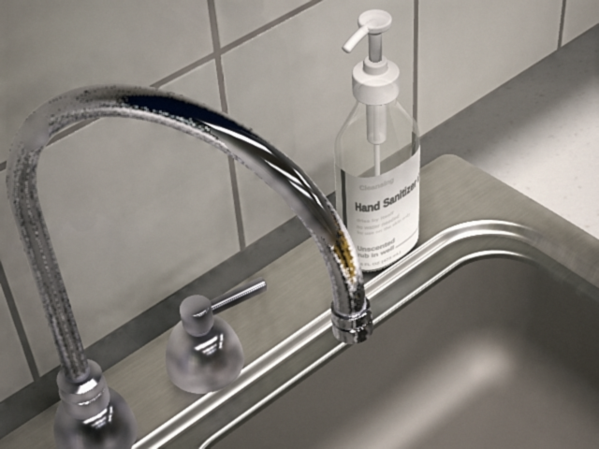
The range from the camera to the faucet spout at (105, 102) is 584 millimetres.
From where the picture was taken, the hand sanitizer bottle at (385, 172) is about 867 millimetres away.
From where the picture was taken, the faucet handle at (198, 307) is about 830 millimetres away.
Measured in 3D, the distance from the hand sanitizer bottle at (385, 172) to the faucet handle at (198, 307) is 173 millimetres.
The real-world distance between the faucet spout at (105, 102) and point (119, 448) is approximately 318 millimetres.
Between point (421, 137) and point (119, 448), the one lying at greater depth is point (421, 137).
